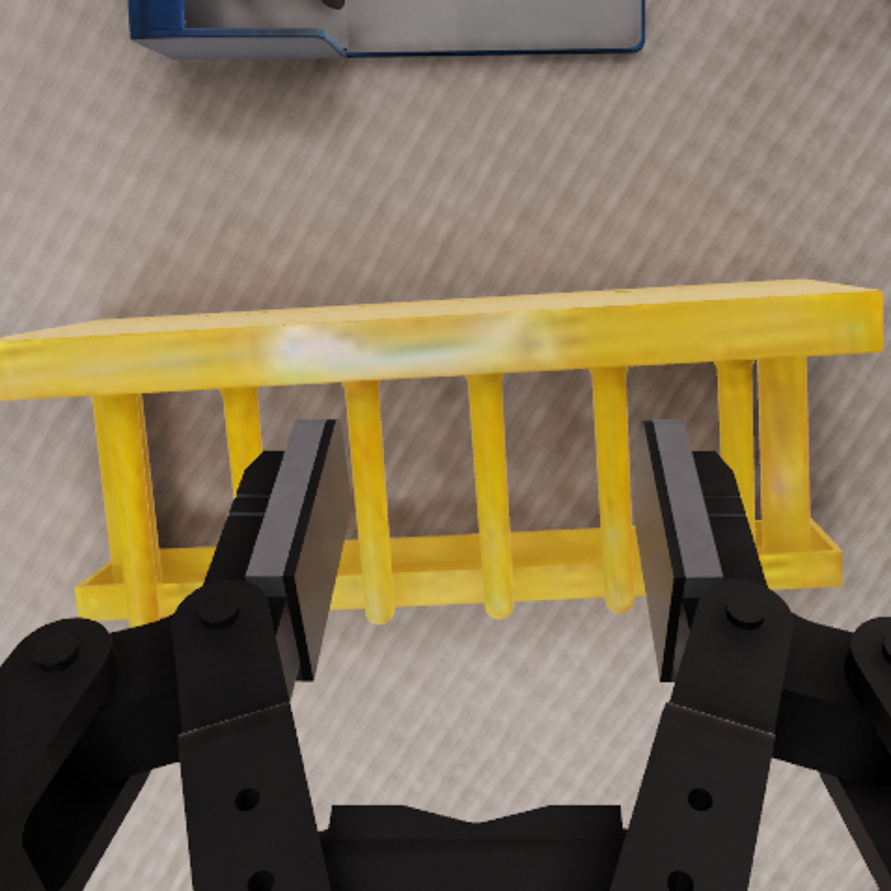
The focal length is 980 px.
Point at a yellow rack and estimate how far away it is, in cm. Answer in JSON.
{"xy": [308, 334], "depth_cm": 23.0}
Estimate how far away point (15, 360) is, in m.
0.23
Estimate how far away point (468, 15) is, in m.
0.28
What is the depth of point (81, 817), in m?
0.12
